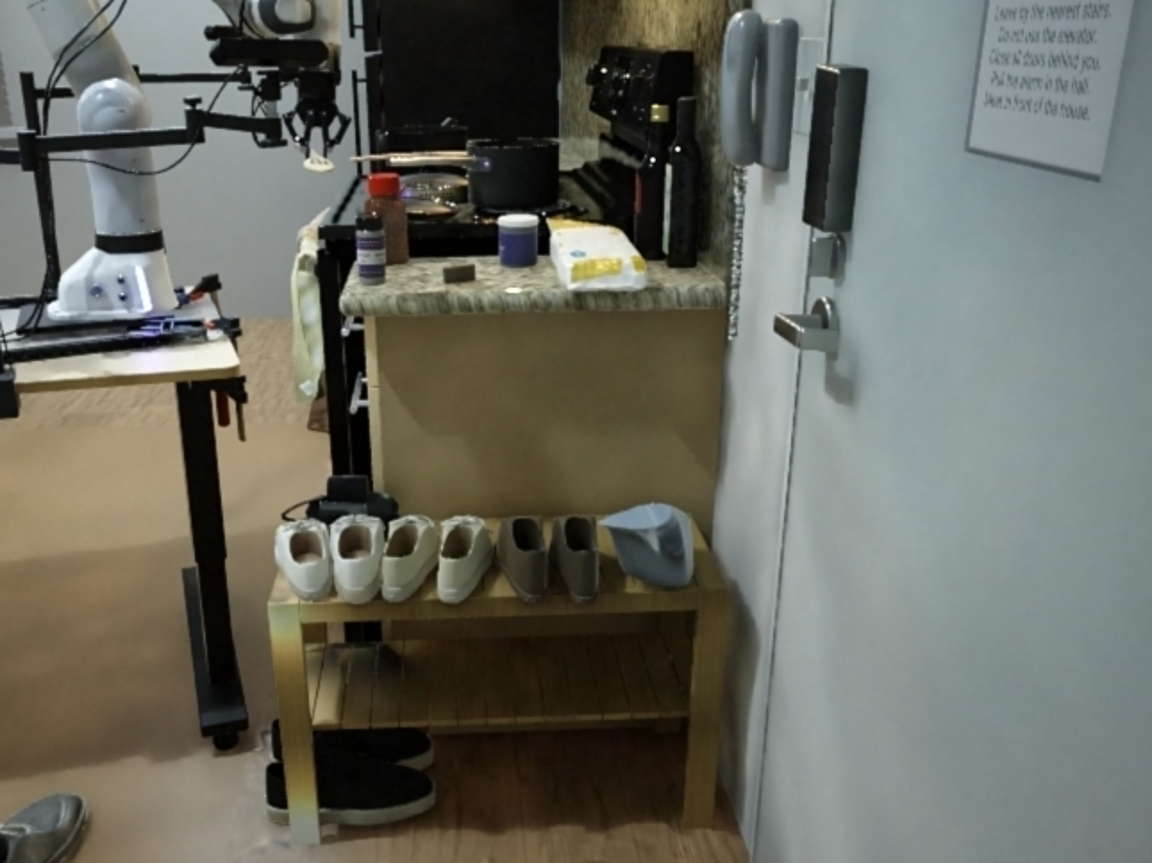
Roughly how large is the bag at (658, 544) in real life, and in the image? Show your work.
Physical size: about 12.5 cm
Edge pixels: (612, 544), (692, 544)
Size in pixels = 692 - 612 = 80 px
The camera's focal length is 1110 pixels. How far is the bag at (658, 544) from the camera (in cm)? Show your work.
Depth = focal length * physical size / size in pixels = 1110 * 12.5 / 80 = 173.4 cm
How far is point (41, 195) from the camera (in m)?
2.164
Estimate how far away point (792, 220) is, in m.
1.455
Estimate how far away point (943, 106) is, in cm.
97.8
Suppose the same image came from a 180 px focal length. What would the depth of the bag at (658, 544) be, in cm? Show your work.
Depth = focal length * physical size / size in pixels = 180 * 12.5 / 80 = 28.1 cm
